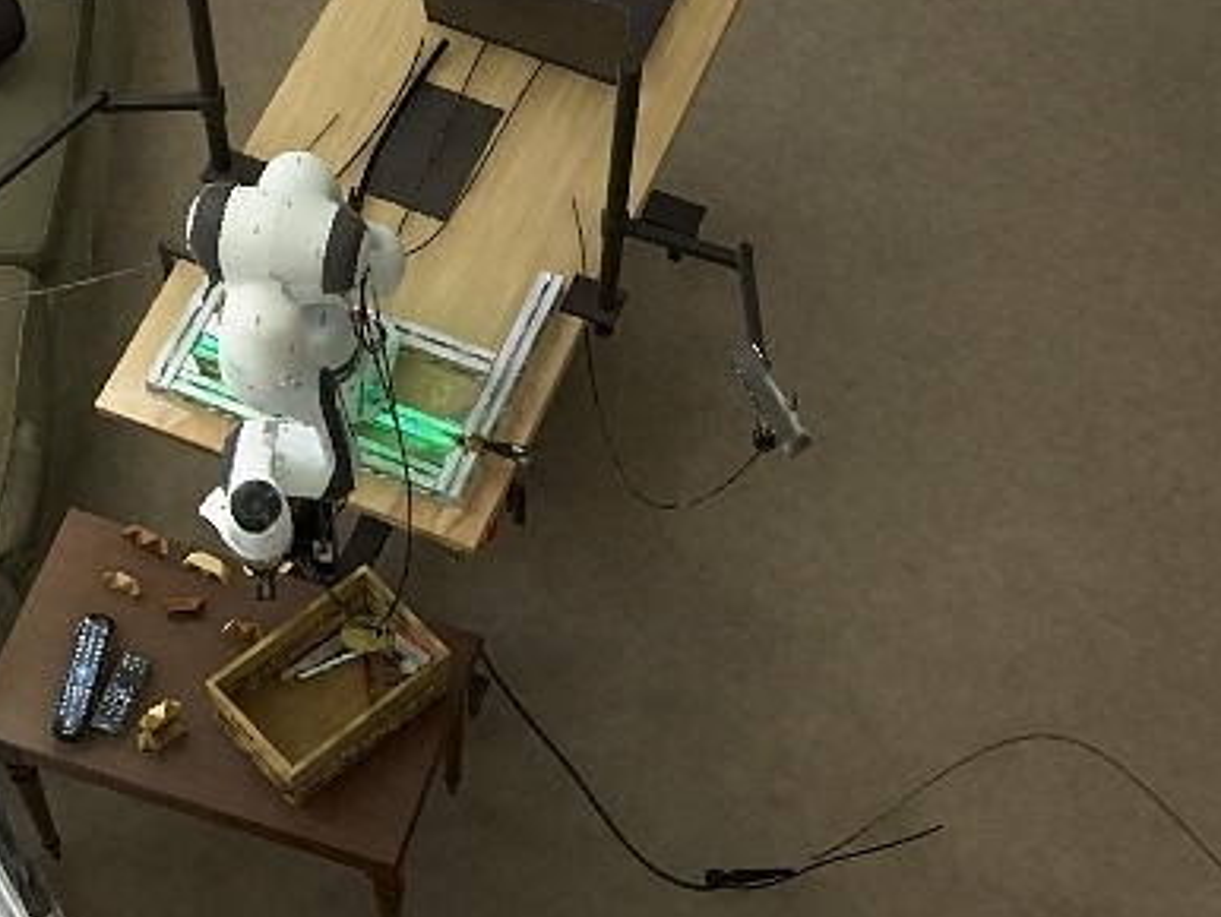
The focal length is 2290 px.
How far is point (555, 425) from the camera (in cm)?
427.5
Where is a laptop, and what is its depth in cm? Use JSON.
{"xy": [564, 7], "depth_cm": 350.9}
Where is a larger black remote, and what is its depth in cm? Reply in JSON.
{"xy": [68, 719], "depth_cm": 332.3}
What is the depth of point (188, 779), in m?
3.327
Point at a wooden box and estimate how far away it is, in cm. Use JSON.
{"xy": [330, 706], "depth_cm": 337.9}
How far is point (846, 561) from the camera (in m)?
4.186
